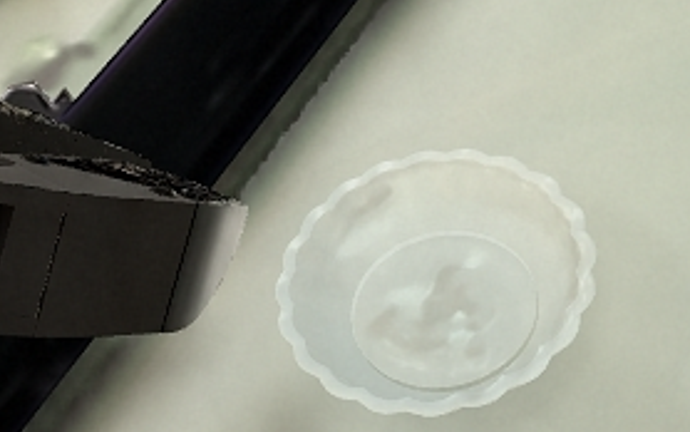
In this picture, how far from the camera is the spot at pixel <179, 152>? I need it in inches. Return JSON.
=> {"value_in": 13.9}
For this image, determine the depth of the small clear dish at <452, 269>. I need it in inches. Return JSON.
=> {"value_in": 12.6}
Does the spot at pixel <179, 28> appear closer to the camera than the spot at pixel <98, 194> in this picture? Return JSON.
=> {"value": false}
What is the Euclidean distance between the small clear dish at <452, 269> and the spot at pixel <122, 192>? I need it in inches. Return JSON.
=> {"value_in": 5.8}
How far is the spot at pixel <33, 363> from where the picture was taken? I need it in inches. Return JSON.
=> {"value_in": 12.5}
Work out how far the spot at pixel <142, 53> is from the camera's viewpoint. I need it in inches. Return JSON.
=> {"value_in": 14.0}
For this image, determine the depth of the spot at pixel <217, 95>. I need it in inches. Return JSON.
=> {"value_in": 14.3}
